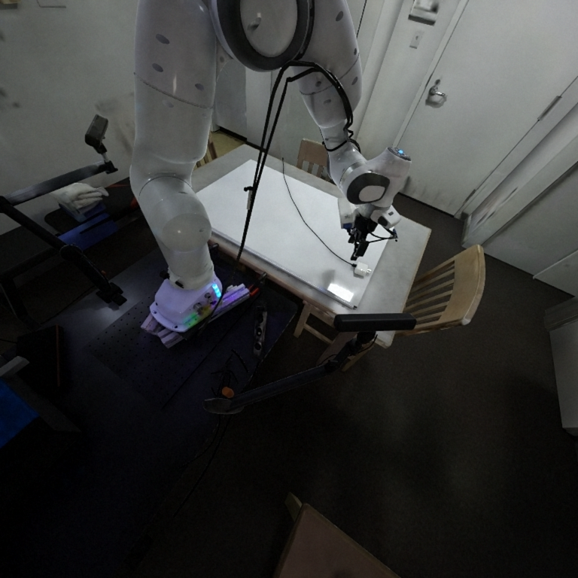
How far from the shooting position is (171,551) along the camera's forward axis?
3.103 feet

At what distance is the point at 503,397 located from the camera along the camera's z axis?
1.50 metres

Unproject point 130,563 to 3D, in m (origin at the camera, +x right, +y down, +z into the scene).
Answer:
(-0.597, 1.033, 0.850)

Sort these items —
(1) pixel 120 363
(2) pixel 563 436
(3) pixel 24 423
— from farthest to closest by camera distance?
(2) pixel 563 436 > (1) pixel 120 363 > (3) pixel 24 423

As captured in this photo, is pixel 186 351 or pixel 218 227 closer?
pixel 186 351

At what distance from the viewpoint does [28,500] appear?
48.3 centimetres

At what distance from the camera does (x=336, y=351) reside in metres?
1.16

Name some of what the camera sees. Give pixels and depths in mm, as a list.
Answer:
- chair [470, 295]: 783 mm
- black slab [47, 346]: 629 mm

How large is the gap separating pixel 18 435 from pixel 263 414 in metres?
0.99

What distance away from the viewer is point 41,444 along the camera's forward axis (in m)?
0.46

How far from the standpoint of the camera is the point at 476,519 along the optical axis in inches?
44.66

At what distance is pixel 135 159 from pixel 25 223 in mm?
482

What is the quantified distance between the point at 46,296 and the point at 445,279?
10.093ft

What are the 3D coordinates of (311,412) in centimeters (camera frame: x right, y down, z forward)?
(12.9, 71.2, 130.6)

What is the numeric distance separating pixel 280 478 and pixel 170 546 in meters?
0.51

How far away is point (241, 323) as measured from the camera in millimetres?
772

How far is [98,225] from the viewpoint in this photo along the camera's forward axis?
1355 millimetres

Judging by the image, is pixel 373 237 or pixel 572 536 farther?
pixel 572 536
